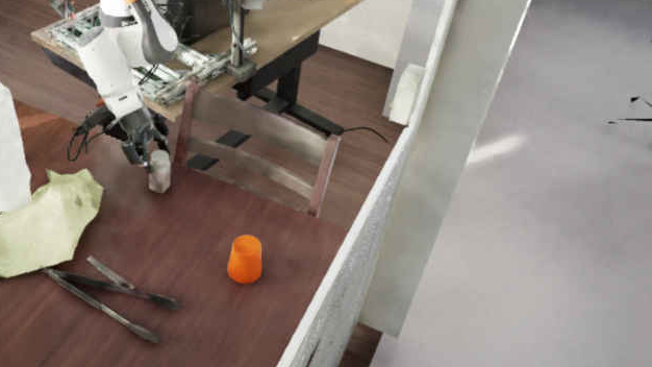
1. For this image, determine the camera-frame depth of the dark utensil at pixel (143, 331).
Around 1.34 m.
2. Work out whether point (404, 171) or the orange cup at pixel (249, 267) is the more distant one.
Point (404, 171).
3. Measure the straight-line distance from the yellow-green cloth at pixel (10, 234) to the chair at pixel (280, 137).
Around 0.66 m.
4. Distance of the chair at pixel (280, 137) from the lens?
Around 1.70 m.
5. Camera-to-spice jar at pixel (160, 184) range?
Around 1.64 m.
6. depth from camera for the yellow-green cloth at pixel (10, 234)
Around 1.43 m.
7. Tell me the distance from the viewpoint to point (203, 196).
Around 1.68 m.
